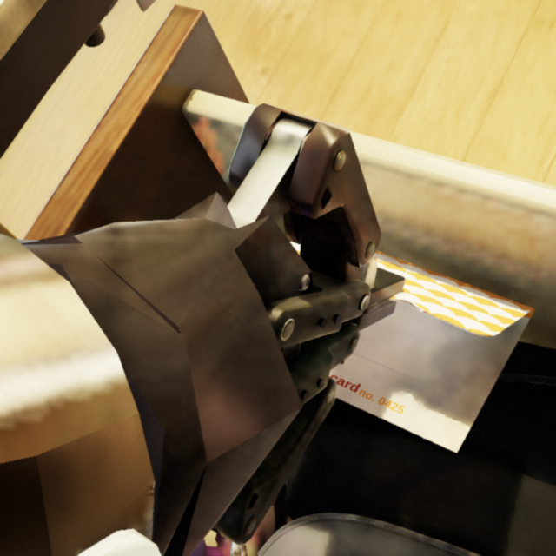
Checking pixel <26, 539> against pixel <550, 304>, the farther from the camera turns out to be pixel <550, 304>.
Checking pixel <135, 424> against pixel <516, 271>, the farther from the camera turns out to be pixel <516, 271>.
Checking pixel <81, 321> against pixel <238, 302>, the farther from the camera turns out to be pixel <238, 302>.
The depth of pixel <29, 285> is 0.13 m.
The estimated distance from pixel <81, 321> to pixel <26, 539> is 0.03 m.
